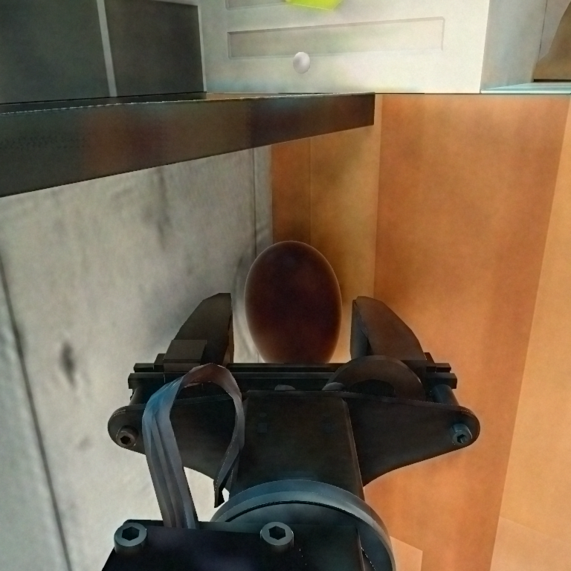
**Question:** Under 5cm from my fingertips to the surface at [277, 161]? Reply YES or NO.
**Answer:** NO

**Question:** left or right to line up w/ the surface at [352, 289]?
**Answer:** With respect to the fingers, the surface at [352, 289] is located on the right.

**Question:** How far should the end effector advance along its axis to be level with the surface at [352, 289]?
**Answer:** In the gripper's forward direction, the gap from the tips to the surface at [352, 289] measures 1.8cm.

**Question:** What planar move lines the claw up with the surface at [329, 201], no forward motion?
**Answer:** Aiming the tool tip at the surface at [329, 201] without moving forward requires 1.5cm to the right and 4.4cm up.

**Question:** The surface at [329, 201] — how far ahead of the fingertips along the approach axis?
**Answer:** The approach-axis offset between the TCP and the surface at [329, 201] is 2.4cm.

**Question:** Up or down from the gripper's aim in the wrist cam: how far to the surface at [352, 289]?
**Answer:** In the tool frame, the up-or-down offset from the tool line to the surface at [352, 289] is 0.8cm up.

